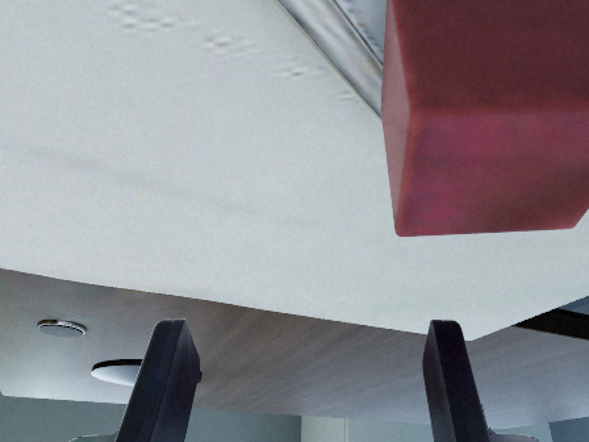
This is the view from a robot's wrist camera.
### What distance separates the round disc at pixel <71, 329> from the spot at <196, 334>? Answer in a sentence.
I get 125 mm.

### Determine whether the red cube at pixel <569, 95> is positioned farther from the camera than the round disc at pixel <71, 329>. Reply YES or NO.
NO

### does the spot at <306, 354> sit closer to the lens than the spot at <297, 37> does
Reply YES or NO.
NO

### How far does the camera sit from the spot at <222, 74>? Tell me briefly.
Maybe 163 mm.

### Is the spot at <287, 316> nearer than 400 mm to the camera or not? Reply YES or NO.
NO

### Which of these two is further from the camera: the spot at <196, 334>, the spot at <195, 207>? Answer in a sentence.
That's the spot at <196, 334>.

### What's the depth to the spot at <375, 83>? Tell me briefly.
Maybe 144 mm.

